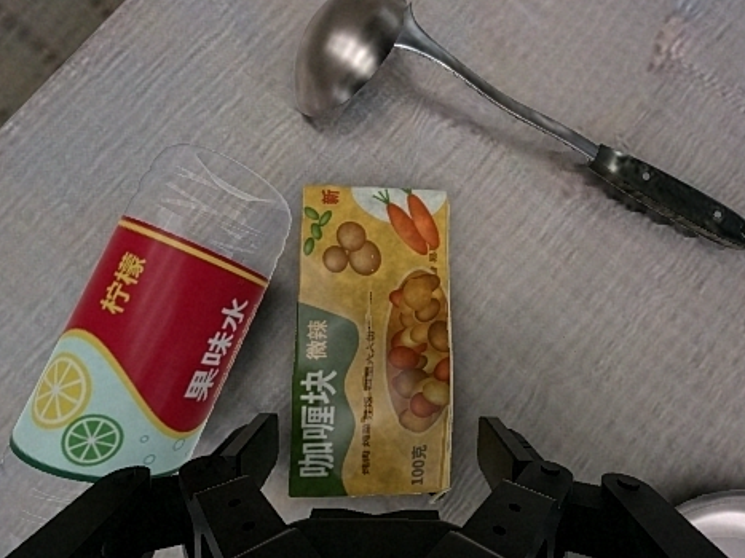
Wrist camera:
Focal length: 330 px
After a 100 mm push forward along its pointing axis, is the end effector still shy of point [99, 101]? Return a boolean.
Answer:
False
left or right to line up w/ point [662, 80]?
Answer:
right
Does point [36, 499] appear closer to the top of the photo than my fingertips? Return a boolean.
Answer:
False
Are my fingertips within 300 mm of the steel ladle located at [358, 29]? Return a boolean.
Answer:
True
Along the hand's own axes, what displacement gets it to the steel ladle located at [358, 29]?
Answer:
9 mm left, then 178 mm up, then 18 mm forward
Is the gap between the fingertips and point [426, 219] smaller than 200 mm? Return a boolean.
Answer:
True
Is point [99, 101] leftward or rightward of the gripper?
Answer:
left
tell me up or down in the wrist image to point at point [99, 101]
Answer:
up
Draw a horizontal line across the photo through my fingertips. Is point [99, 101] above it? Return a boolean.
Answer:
True
